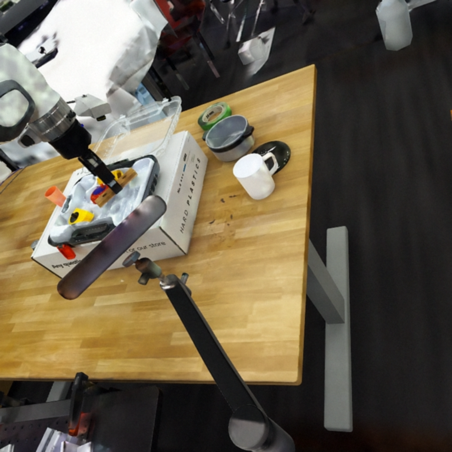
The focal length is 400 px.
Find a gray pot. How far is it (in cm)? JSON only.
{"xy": [222, 140], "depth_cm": 114.2}
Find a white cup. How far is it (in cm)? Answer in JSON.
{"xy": [261, 180], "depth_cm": 89.9}
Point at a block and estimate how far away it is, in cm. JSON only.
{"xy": [123, 180], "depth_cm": 92.2}
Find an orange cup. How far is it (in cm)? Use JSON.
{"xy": [52, 195], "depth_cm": 110.6}
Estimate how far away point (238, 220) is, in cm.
93.4
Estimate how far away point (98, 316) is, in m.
0.966
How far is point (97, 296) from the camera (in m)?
1.013
